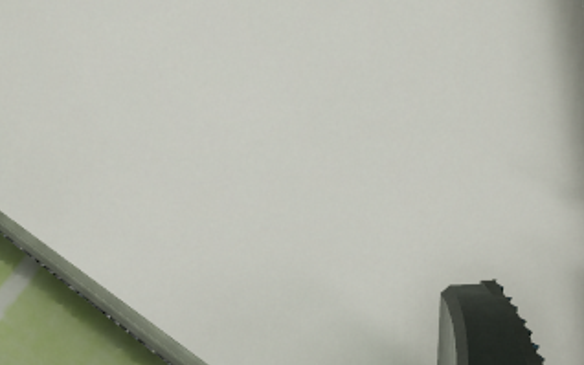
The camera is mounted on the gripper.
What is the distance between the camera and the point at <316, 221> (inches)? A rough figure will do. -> roughly 6 in
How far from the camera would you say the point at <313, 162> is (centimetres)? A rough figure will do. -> roughly 15 cm
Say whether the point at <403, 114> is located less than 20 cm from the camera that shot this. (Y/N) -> Y
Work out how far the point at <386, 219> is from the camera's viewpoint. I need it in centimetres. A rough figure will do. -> roughly 14 cm
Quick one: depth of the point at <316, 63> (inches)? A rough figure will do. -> roughly 6 in
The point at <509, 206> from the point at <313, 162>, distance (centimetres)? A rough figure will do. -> roughly 3 cm
